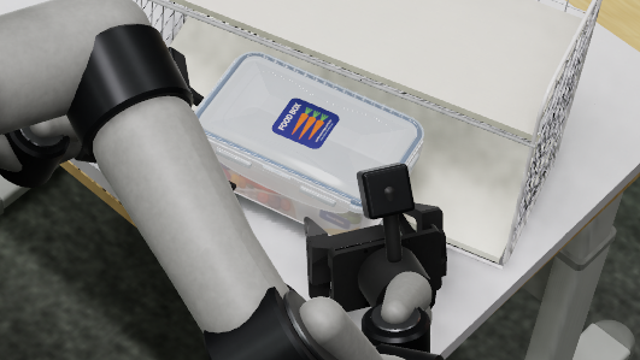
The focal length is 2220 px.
Looking at the spot at pixel (532, 169) and the spot at pixel (15, 195), the one further back is the spot at pixel (15, 195).
Looking through the camera, the spot at pixel (285, 48) is about 197 cm away.
Of the two, the spot at pixel (533, 37) and the spot at pixel (574, 242), the farther is the spot at pixel (574, 242).
The camera sees the spot at pixel (392, 283) at a depth of 189 cm.
